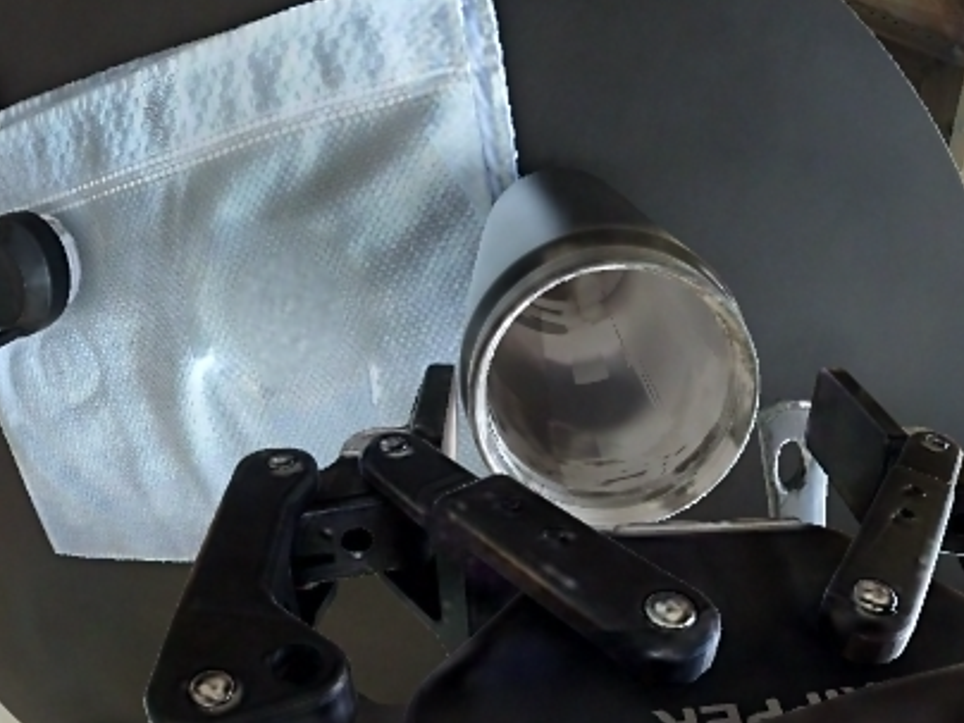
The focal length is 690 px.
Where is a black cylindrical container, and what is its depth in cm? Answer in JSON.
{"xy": [564, 402], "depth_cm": 26.4}
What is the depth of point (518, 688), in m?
0.07
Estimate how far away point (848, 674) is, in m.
0.07
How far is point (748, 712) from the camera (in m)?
0.06
